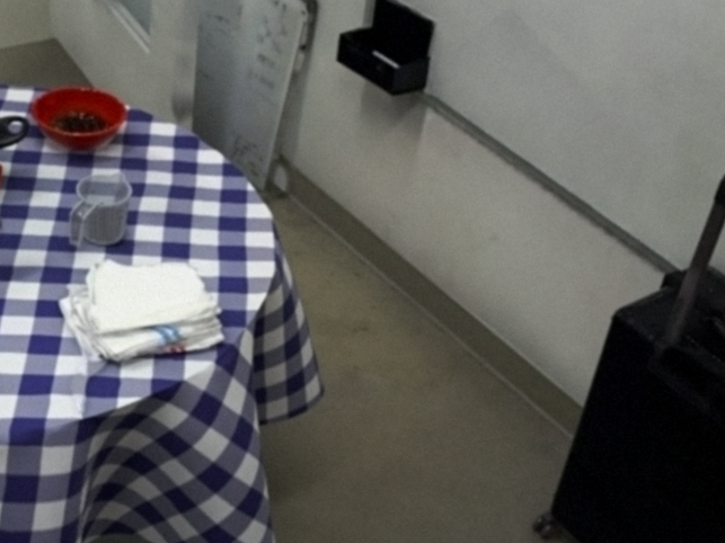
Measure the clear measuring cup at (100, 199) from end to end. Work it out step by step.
True size ≈ 11.2 cm
Edges: (100, 174), (100, 245)
Apparent size = 245 − 174 = 71 px
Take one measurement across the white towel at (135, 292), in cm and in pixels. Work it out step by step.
True size ≈ 17.7 cm
Edges: (88, 301), (202, 281)
Apparent size = √((202 − 88)² + (301 − 281)²) = 116 px
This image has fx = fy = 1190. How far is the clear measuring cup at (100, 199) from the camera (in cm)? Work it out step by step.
Depth = focal length × true size / apparent size = 1190 × 11.2 / 71 = 187.7 cm
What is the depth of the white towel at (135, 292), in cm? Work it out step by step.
Depth = focal length × true size / apparent size = 1190 × 17.7 / 116 = 181.6 cm
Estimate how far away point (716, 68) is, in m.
2.169
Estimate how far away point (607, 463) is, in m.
2.289
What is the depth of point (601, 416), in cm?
226.1
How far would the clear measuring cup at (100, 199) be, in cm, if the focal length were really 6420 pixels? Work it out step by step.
Depth = focal length × true size / apparent size = 6420 × 11.2 / 71 = 1012.7 cm
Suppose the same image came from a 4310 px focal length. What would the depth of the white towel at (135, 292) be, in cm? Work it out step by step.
Depth = focal length × true size / apparent size = 4310 × 17.7 / 116 = 657.6 cm
